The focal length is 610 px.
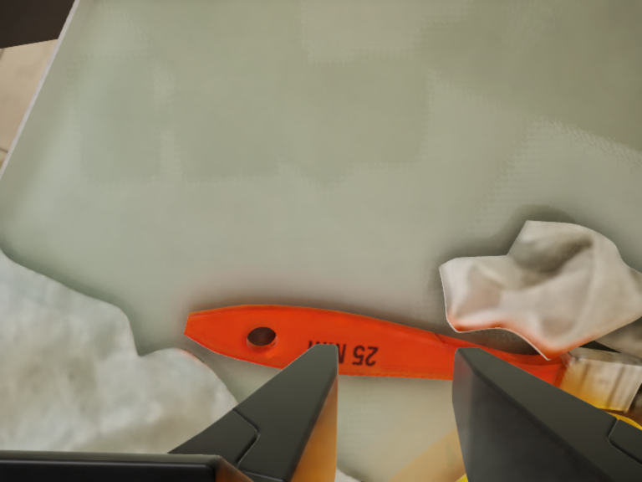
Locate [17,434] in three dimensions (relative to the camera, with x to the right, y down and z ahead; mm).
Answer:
(-94, 60, 189)

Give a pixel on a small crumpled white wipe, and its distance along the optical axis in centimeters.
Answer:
(578, 294), 17.4 centimeters

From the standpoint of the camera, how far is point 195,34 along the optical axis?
0.524 ft

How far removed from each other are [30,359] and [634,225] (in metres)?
0.192

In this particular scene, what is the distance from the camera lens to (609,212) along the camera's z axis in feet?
0.638

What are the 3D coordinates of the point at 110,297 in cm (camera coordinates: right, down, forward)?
(-6.3, 1.7, 18.2)

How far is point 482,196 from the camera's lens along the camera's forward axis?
18.7 cm

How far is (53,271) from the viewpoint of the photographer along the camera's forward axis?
17.7 cm

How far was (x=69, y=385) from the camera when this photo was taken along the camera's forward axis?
0.186 meters

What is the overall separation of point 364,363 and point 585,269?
7.2 cm

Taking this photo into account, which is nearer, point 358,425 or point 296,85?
point 296,85

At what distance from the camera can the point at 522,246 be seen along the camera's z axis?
0.609ft

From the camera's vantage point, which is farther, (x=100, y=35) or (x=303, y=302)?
(x=303, y=302)

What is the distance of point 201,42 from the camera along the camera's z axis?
0.161m

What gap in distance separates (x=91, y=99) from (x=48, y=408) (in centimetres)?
9.5

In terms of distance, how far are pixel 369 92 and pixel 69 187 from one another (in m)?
0.087

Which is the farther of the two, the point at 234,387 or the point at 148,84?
the point at 234,387

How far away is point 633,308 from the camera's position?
0.587 ft
